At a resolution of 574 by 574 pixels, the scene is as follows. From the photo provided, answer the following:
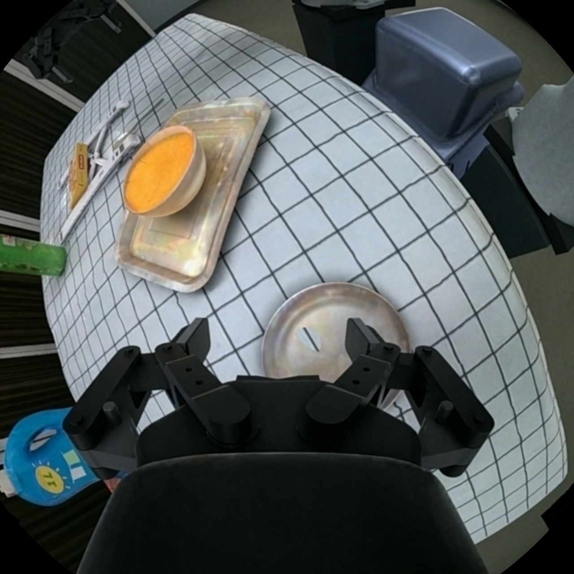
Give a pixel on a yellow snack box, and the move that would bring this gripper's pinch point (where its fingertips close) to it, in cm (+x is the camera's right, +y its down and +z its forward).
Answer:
(76,165), offset (-40.6, -26.4, 16.2)

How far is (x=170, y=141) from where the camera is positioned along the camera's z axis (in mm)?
242

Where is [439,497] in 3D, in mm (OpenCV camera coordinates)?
(23, 31, 22)

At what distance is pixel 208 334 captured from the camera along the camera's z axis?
14.4cm

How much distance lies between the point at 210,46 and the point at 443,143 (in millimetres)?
485

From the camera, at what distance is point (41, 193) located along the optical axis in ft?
1.803

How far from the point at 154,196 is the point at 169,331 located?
16.0 centimetres

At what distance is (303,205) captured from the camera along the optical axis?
0.240 m

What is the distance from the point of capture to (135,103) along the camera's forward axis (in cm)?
34.6

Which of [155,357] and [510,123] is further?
[510,123]

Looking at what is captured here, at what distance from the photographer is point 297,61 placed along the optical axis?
0.256 metres

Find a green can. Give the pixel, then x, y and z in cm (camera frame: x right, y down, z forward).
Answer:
(53, 266), at (-46.8, -4.2, 33.4)

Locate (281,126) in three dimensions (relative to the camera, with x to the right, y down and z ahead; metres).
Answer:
(-0.007, -0.192, 0.252)

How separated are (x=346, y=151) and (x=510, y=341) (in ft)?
0.871

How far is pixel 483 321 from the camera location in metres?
0.186

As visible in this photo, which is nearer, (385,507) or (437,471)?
(385,507)

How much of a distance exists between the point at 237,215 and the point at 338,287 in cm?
13.3

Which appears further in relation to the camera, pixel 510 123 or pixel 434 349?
pixel 510 123

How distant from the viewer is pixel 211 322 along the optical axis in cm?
25.9

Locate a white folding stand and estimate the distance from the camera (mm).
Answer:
[87,196], 330 mm
